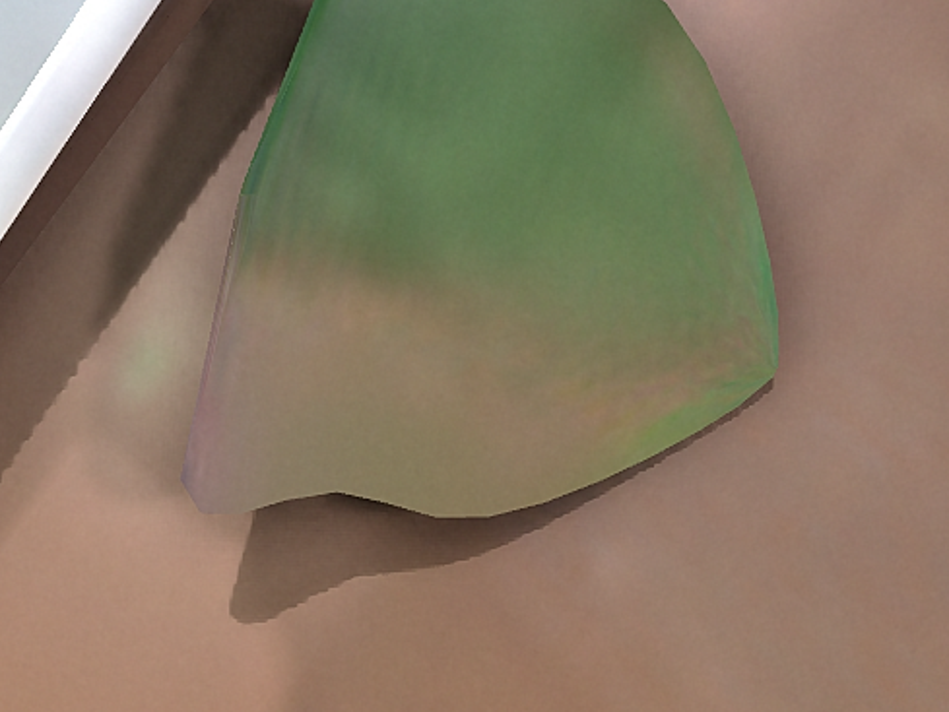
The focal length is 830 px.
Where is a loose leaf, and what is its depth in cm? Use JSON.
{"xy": [569, 154], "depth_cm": 7.6}
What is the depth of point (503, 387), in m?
0.080
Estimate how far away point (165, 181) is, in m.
0.097
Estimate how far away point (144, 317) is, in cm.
9.7
